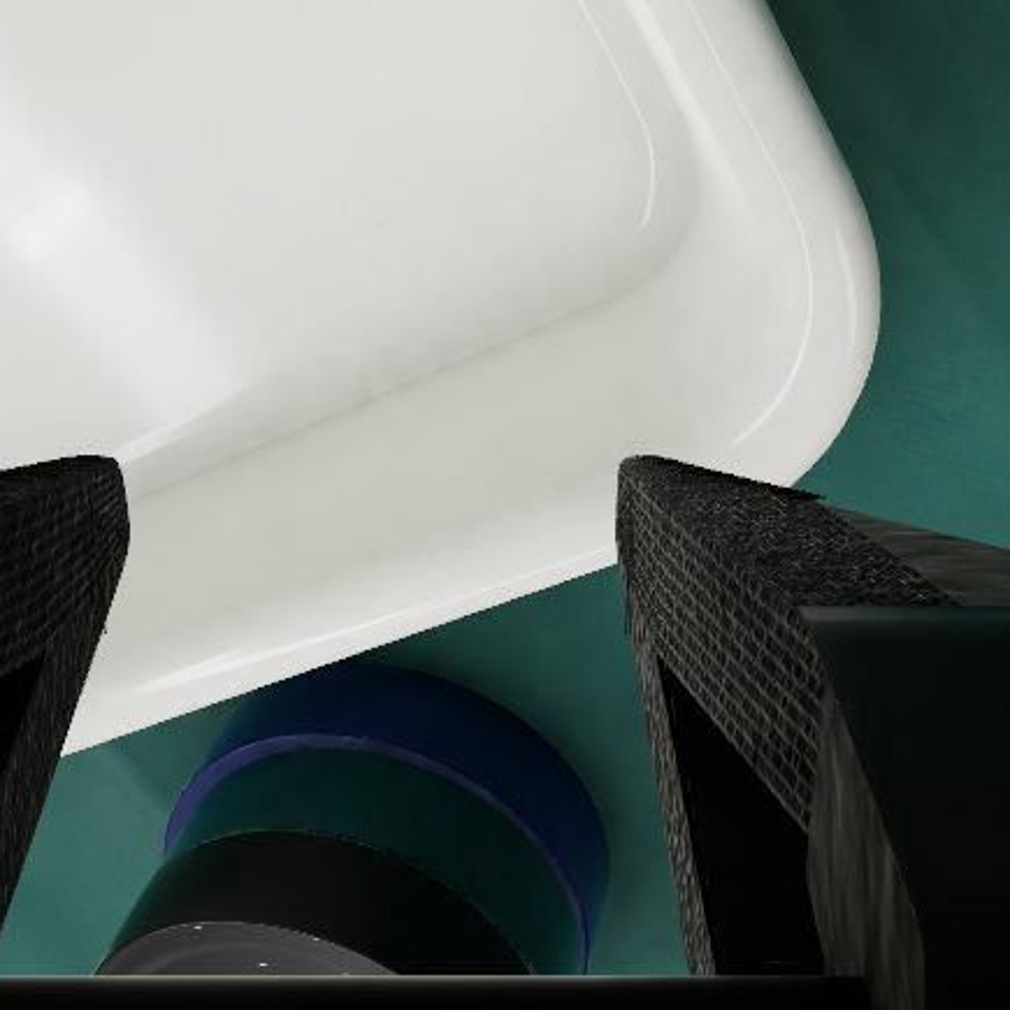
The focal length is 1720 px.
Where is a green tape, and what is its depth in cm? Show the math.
Position in the image: (374, 797)
Edges: (202, 796), (566, 892)
Apparent size = √((566 - 202)² + (892 - 796)²) = 376 px
Real size ≈ 6.0 cm
Depth = focal length × real size / apparent size = 1720 × 6.0 / 376 = 27.4 cm
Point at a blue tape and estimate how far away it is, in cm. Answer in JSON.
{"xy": [465, 725], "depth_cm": 27.7}
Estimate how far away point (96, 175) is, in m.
0.25
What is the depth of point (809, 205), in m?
0.19
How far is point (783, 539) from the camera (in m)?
0.11
